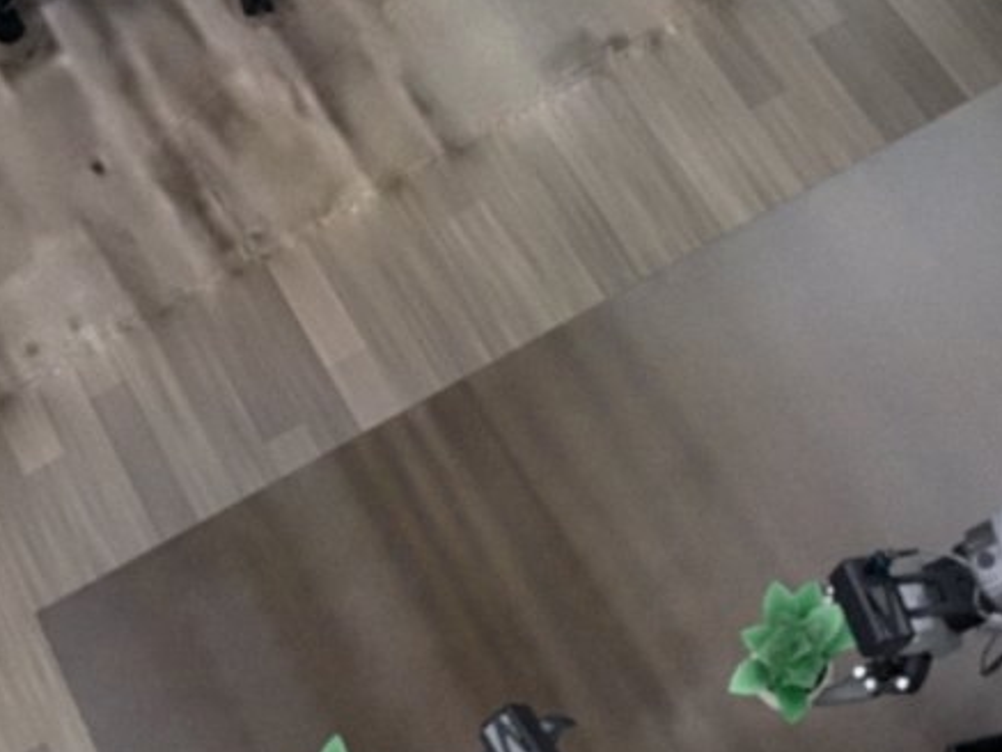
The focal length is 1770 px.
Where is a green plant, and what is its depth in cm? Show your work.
Position in the image: (815, 638)
Edges: (761, 699), (822, 598)
Apparent span = sqrt((822 - 761)**2 + (699 - 598)**2) = 118 px
Actual span ~ 8.9 cm
Distance = focal length * actual span / apparent span = 1770 * 8.9 / 118 = 133.5 cm
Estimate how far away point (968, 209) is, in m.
1.63
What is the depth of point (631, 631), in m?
1.55
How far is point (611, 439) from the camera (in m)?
1.62
